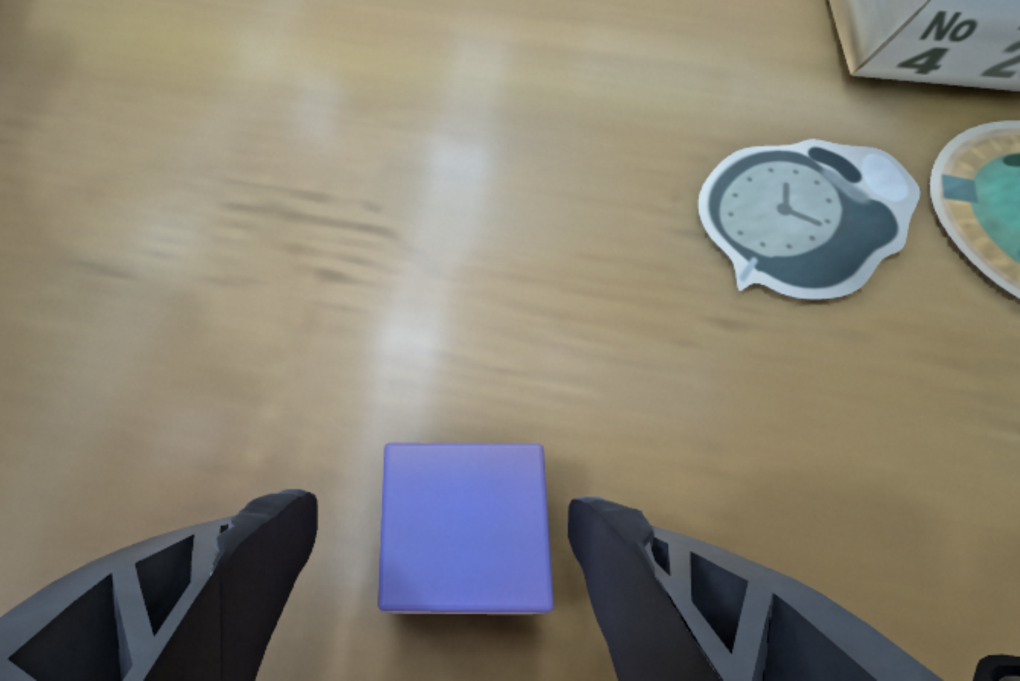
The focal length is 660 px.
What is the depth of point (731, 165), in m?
0.18
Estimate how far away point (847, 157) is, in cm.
18.2
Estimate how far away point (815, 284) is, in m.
0.17
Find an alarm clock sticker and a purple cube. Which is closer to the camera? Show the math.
Alarm clock sticker: at (830, 200), depth ≈ 17.6 cm
Purple cube: at (483, 543), depth ≈ 11.5 cm
Compare the depths: 11.5 < 17.6
Closer to the camera: purple cube
